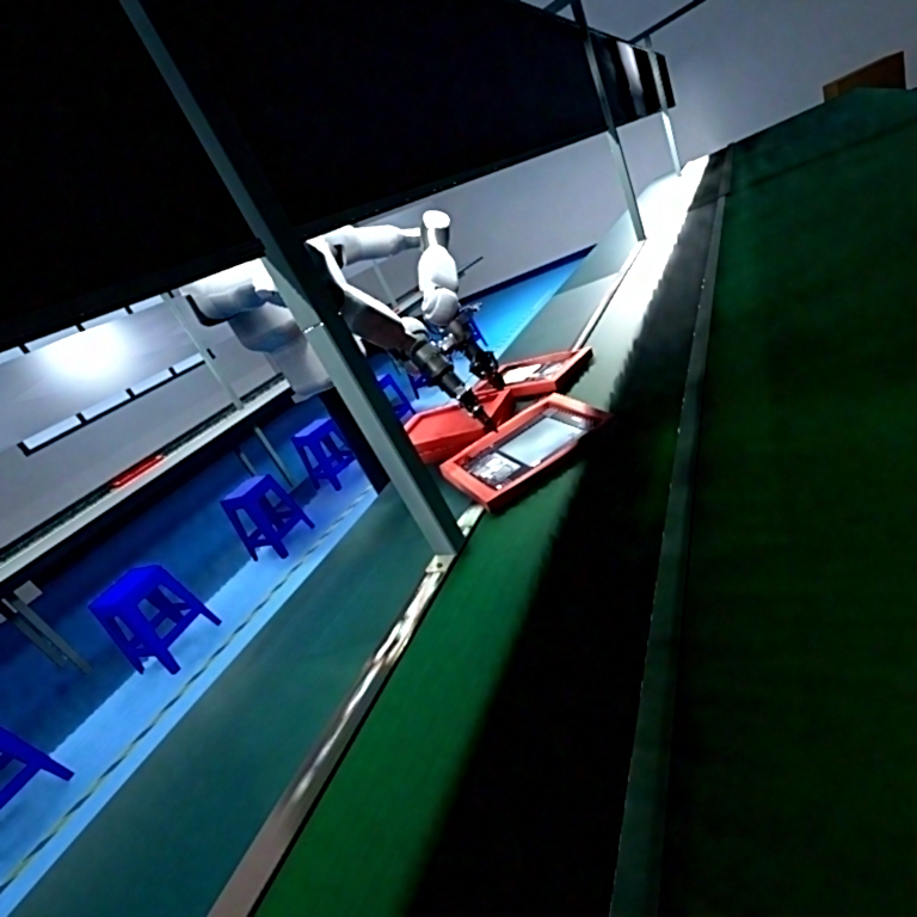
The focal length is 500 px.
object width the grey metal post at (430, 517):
6.0 cm
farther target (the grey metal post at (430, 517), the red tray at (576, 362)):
the red tray
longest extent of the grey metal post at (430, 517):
43.0 cm
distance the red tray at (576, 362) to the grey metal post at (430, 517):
73.4 cm
